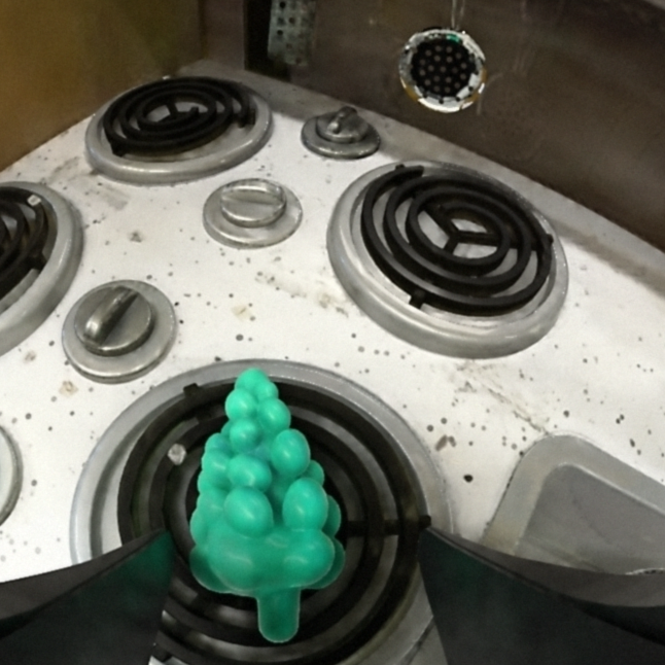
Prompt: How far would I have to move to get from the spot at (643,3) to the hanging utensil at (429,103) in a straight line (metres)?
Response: approx. 0.14 m

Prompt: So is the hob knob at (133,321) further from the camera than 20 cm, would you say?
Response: no

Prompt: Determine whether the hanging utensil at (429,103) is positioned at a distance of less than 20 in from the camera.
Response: yes

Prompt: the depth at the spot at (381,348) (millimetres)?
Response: approx. 192 mm

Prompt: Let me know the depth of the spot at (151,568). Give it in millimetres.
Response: approx. 87 mm

